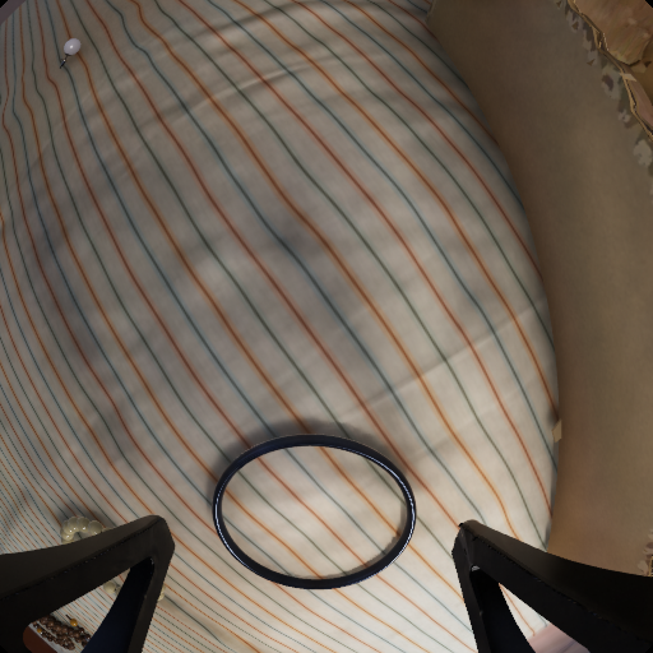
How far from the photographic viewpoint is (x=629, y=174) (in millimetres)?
33

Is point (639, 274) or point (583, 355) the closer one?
point (639, 274)

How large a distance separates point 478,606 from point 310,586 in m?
0.067

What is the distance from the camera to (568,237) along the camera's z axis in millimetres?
63

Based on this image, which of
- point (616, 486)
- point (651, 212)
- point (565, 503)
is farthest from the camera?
point (565, 503)

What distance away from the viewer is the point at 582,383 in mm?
71

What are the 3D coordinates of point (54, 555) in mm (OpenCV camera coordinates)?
(-53, 45, 33)

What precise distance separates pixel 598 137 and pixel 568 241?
3.2cm

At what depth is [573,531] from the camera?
0.075m

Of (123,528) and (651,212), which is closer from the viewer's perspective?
(651,212)

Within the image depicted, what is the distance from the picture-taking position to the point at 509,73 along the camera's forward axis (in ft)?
0.184

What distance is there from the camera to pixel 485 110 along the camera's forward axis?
7.8cm

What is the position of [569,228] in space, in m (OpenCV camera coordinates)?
(0.062, -0.025, 0.061)

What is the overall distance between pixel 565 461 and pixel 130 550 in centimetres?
13.7

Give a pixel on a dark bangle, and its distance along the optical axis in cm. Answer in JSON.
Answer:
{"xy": [404, 490], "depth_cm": 8.7}

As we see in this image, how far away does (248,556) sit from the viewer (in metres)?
0.093

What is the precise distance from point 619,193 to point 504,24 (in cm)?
5.5

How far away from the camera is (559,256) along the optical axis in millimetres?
71
